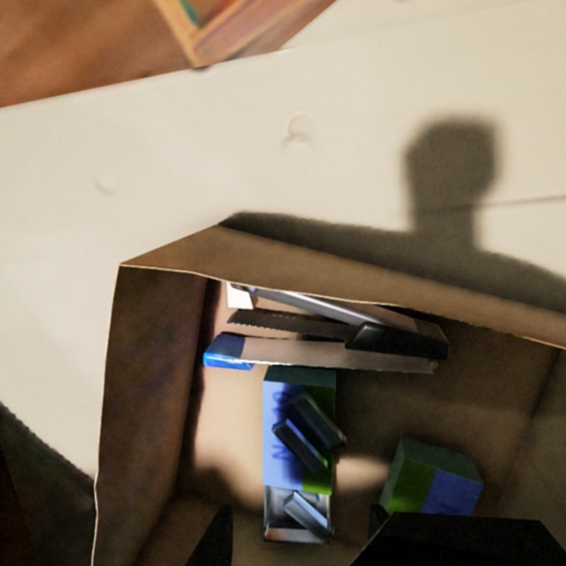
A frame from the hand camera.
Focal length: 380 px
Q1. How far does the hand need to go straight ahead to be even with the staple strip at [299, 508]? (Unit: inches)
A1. 1.9

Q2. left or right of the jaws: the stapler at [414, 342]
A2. right

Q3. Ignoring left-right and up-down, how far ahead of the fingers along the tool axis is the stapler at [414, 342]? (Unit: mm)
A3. 37

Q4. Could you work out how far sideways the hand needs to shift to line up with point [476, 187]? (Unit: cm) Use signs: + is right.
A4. +6.8

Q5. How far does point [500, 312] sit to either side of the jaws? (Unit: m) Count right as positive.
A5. +0.060

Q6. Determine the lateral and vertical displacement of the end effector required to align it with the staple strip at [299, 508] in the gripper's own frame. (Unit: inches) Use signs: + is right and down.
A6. [+0.1, +1.9]

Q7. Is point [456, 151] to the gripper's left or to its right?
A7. right

